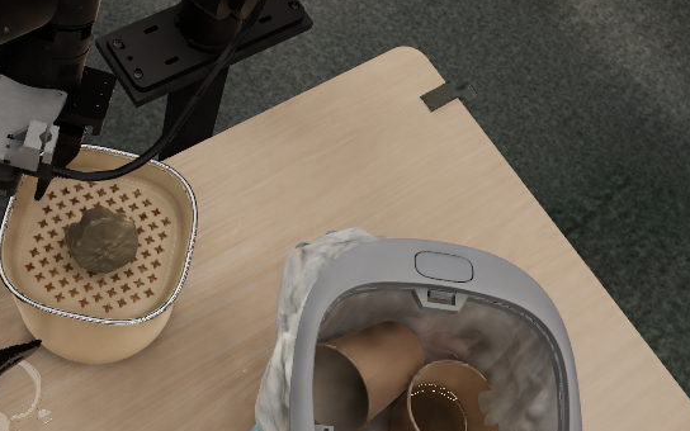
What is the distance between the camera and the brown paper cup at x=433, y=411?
around 78.9 centimeters
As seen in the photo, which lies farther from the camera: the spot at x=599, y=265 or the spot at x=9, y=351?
the spot at x=599, y=265
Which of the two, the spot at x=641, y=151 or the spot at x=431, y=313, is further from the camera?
the spot at x=641, y=151
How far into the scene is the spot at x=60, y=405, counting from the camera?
around 81.5 centimeters
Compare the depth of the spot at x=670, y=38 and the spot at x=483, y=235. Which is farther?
the spot at x=670, y=38
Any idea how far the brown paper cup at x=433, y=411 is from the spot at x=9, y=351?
around 33.6 centimeters
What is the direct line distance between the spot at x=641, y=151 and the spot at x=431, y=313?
around 124.7 centimeters
